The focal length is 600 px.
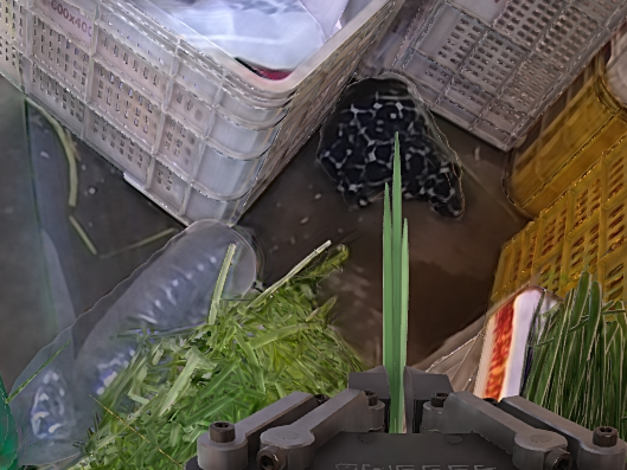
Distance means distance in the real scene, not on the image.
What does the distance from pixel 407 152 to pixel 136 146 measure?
1.455 feet

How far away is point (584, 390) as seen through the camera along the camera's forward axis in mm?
362

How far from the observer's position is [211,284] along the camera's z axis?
71.1 centimetres

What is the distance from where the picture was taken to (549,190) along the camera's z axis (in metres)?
1.027

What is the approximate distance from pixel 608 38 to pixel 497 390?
762 mm

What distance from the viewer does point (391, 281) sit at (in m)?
0.247

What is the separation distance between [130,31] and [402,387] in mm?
534

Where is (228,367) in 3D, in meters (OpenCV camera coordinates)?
(-0.082, 0.128, 0.564)

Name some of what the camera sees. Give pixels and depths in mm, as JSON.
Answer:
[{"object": "white plastic crate", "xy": [254, 140], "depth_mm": 651}, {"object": "green onion stalk", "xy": [390, 282], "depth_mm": 247}]

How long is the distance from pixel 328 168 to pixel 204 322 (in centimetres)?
36.0

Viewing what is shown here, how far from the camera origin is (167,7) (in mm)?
601

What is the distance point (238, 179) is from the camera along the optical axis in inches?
28.07

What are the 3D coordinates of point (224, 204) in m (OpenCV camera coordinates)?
(-0.113, -0.038, 0.753)

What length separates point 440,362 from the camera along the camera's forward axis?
0.492 metres

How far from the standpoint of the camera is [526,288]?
1.331 ft
